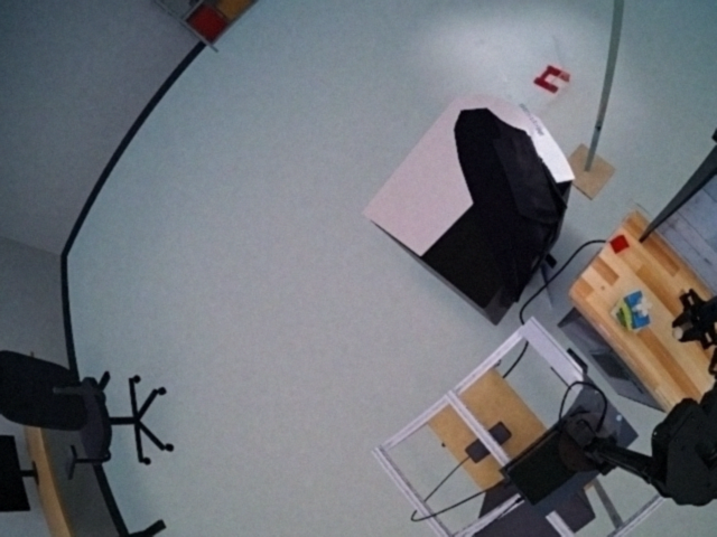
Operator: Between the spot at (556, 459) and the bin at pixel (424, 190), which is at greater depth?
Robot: the bin at pixel (424, 190)
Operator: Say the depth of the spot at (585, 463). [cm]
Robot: approx. 41.6 centimeters
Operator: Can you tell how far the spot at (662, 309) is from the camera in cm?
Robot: approx. 49.8 centimeters
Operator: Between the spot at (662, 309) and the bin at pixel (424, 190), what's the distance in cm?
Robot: approx. 63.6 centimeters
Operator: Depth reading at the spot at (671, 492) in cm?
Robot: approx. 15.5 centimeters
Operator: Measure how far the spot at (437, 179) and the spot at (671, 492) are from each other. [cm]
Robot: approx. 80.7 centimeters
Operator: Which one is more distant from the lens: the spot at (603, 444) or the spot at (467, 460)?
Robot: the spot at (467, 460)
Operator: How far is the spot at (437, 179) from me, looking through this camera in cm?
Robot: approx. 84.4 centimeters
